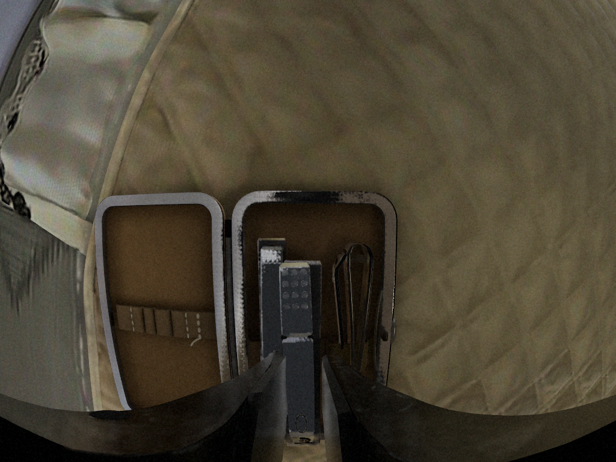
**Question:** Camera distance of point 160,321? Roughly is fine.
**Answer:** Approx. 11 centimeters.

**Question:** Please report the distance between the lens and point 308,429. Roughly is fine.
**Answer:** Approx. 9 centimeters.

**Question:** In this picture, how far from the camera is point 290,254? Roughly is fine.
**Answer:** Approx. 11 centimeters.

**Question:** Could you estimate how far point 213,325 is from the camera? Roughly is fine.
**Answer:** Approx. 11 centimeters.

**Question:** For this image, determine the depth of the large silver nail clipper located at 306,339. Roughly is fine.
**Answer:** Approx. 9 centimeters.

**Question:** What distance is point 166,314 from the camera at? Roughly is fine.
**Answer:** Approx. 11 centimeters.

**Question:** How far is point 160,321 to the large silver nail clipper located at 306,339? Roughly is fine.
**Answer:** Approx. 6 centimeters.

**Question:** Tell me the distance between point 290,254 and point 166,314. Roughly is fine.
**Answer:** Approx. 6 centimeters.

